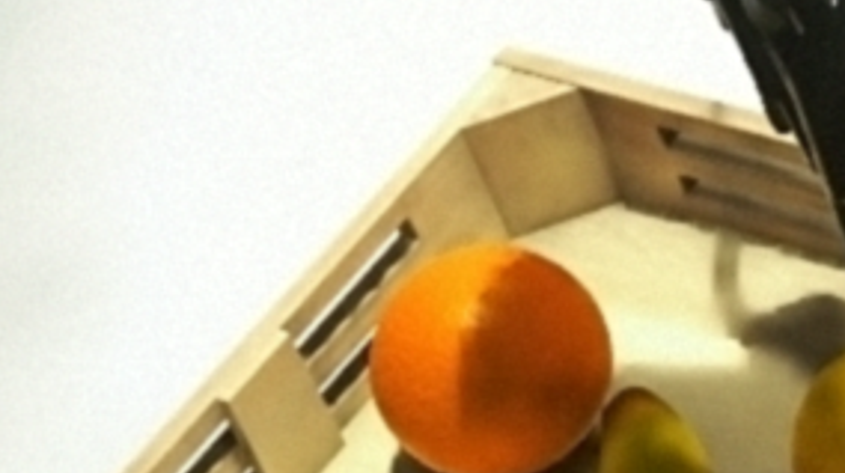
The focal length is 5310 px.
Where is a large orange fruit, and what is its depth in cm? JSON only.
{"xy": [507, 376], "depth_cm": 155.1}
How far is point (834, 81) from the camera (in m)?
1.382
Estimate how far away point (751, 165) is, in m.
1.623
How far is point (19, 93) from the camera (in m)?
1.815
